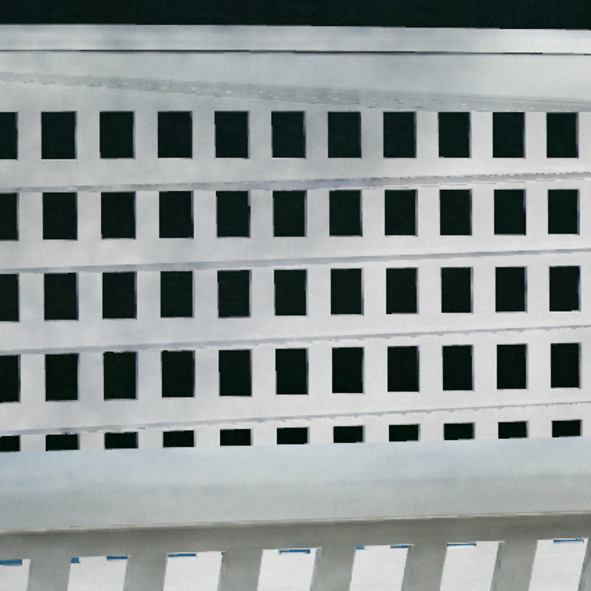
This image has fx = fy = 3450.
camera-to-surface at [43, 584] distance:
36.5 centimetres
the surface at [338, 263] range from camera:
61.6 centimetres
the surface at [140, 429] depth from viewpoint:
60.5 centimetres
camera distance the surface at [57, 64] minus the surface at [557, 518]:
22.0 centimetres
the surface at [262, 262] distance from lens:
61.1 centimetres
